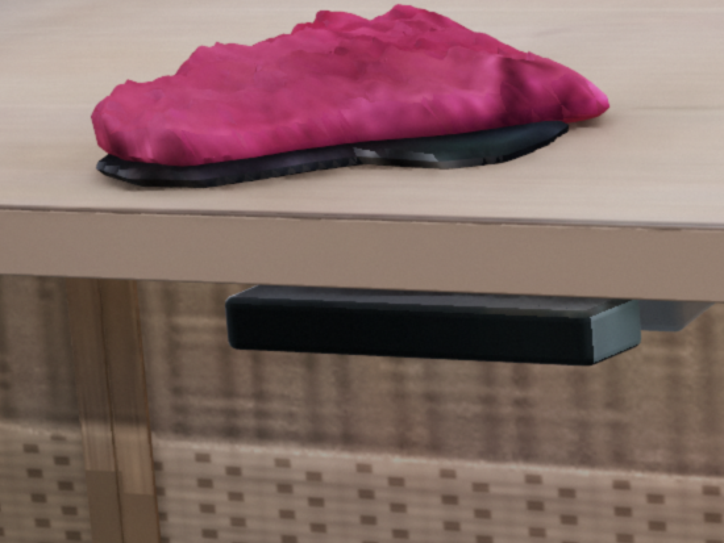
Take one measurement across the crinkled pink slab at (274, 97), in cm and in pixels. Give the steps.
True span ≈ 17.4 cm
Edges: (92, 111), (580, 74)
Apparent span = √((580 - 92)² + (111 - 74)²) = 489 px
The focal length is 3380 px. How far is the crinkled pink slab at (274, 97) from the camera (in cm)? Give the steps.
Distance = focal length × true span / apparent span = 3380 × 17.4 / 489 = 120.3 cm
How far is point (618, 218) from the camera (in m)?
1.067
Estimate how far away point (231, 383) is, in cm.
238.1
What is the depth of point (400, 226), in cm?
109.5
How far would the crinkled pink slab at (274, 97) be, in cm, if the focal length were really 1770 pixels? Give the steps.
Distance = focal length × true span / apparent span = 1770 × 17.4 / 489 = 63.0 cm
